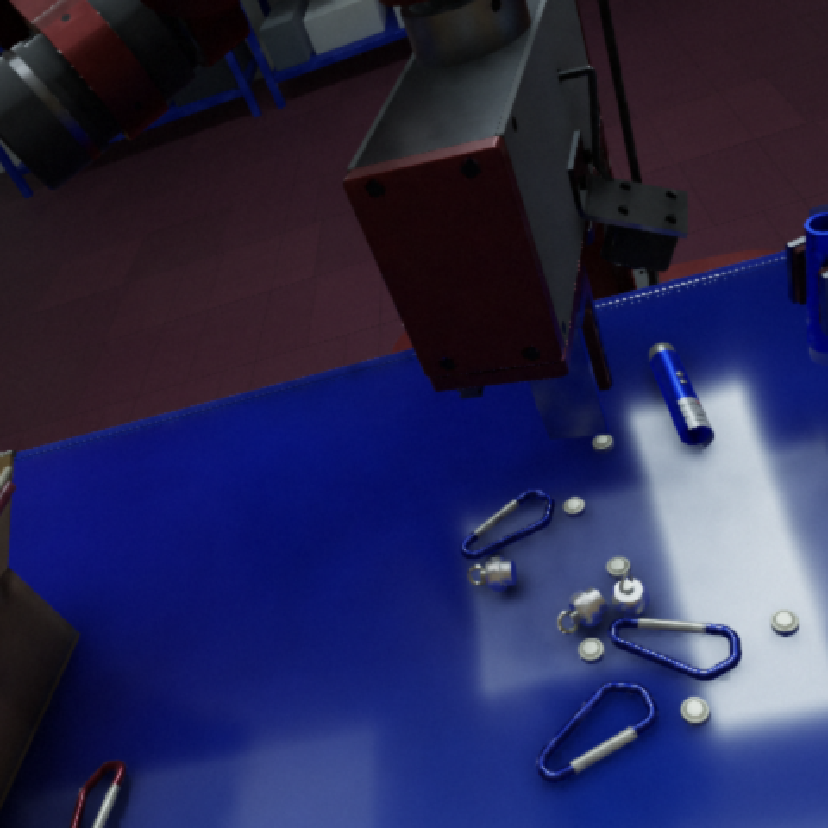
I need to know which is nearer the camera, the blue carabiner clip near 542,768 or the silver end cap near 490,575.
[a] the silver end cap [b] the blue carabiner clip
b
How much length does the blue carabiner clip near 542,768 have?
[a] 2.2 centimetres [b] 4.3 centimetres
b
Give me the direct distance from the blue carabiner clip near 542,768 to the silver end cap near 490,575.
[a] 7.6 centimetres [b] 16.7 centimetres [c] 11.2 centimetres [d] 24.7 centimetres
a
